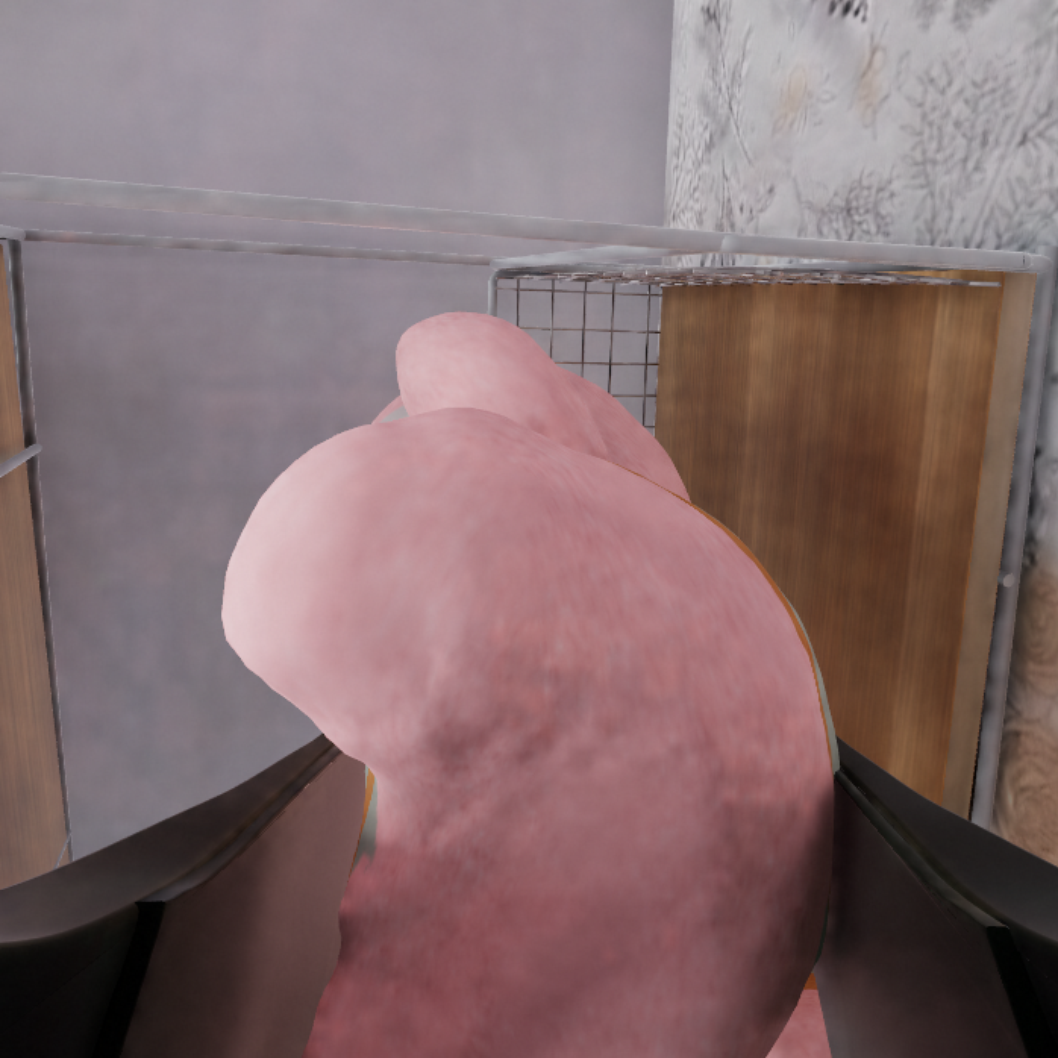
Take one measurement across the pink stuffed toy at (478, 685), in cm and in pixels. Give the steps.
Physical size ≈ 6.3 cm
Edges: (269, 685), (824, 685)
Size in pixels = 824 - 269 = 555 px
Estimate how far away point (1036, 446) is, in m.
0.204
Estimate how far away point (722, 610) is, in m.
0.104
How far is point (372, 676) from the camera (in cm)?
9.0
